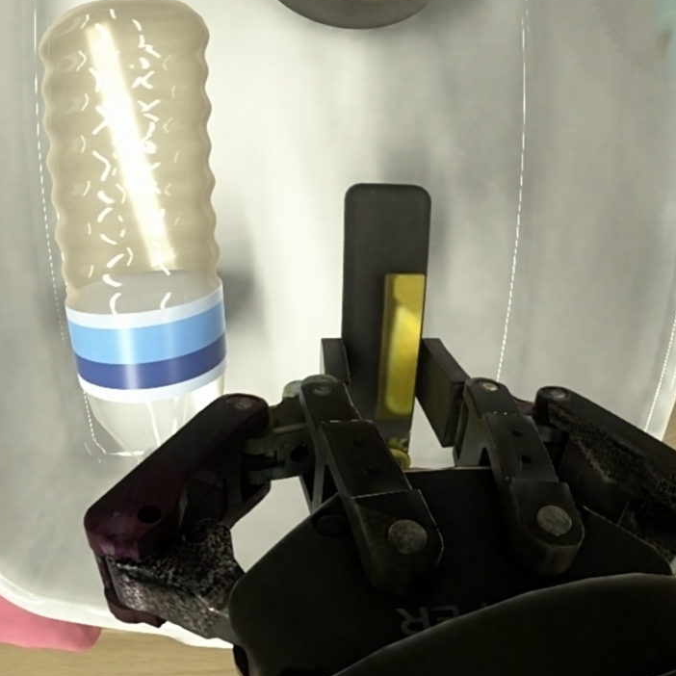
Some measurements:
Query: Say the depth of the spot at pixel (565, 375).
Result: 19.3 cm.
Query: The clear plastic bottle at pixel (159, 99) to the spot at pixel (366, 222), how far?
Result: 7.5 cm.
Query: What distance is there between the spot at pixel (565, 375) and the spot at pixel (315, 101)?
Result: 15.1 cm.
Query: Tell me the distance from the camera to the clear plastic bottle at pixel (159, 99).
Result: 13.7 cm.
Query: Need depth of the spot at pixel (315, 101) from the camera.
Result: 19.2 cm.
Query: Not the pixel distance, the real one: how far is the spot at pixel (463, 41) from the spot at pixel (351, 156)?
Result: 7.2 cm.
